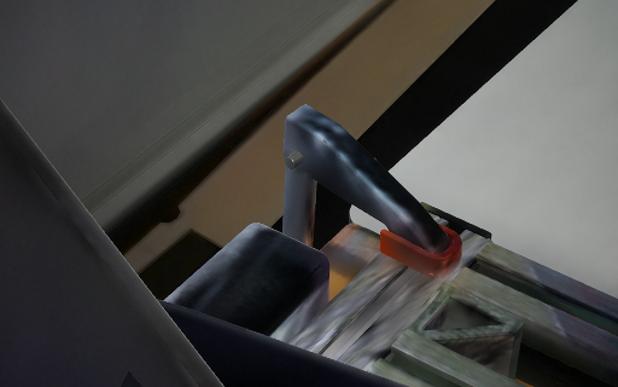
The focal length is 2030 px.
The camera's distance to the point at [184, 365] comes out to 314 mm.
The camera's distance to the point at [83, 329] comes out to 332 mm.
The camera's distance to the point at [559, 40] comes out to 1103 mm.
